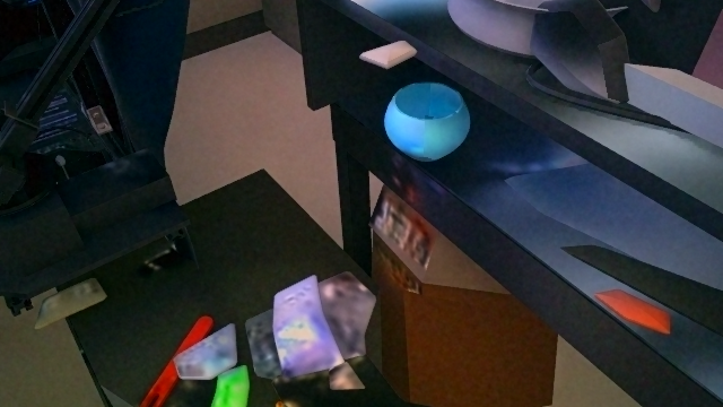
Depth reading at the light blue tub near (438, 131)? 751 mm
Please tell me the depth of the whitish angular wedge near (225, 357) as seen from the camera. 857 mm
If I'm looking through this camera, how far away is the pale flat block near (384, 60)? 563 mm
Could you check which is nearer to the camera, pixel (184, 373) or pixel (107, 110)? Pixel (184, 373)
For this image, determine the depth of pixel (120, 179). 710 mm
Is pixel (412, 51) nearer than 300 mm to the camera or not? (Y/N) N
